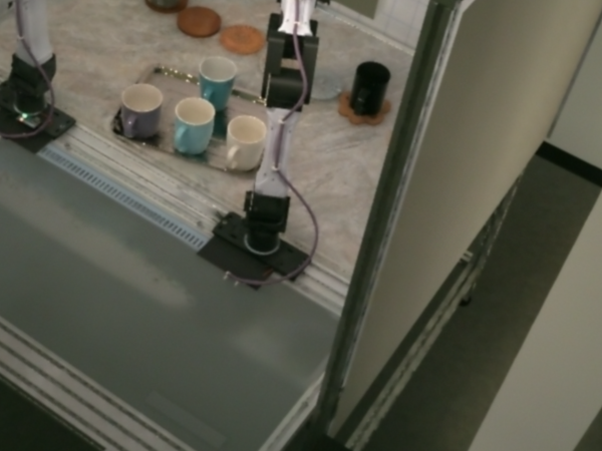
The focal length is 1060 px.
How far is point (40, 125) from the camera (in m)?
2.270
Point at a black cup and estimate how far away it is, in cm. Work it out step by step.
Location: (363, 91)
Edge pixels: (362, 115), (376, 62)
Span in the image = √((376 - 362)² + (115 - 62)²) = 55 px
Actual span ≈ 12.4 cm
Depth = focal length × actual span / span in the image = 1060 × 12.4 / 55 = 239.0 cm
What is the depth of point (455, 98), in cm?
139.2
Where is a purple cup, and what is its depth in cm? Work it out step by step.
Location: (146, 101)
Edge pixels: (141, 84), (141, 137)
Span in the image = 137 - 84 = 53 px
Actual span ≈ 11.5 cm
Depth = focal length × actual span / span in the image = 1060 × 11.5 / 53 = 230.0 cm
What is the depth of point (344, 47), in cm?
259.2
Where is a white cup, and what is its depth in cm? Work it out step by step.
Location: (246, 138)
Edge pixels: (242, 170), (249, 116)
Span in the image = √((249 - 242)² + (170 - 116)²) = 54 px
Actual span ≈ 11.5 cm
Depth = focal length × actual span / span in the image = 1060 × 11.5 / 54 = 225.7 cm
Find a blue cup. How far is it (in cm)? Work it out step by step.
Location: (220, 91)
Edge pixels: (217, 56), (217, 111)
Span in the image = 111 - 56 = 55 px
Actual span ≈ 12.3 cm
Depth = focal length × actual span / span in the image = 1060 × 12.3 / 55 = 237.1 cm
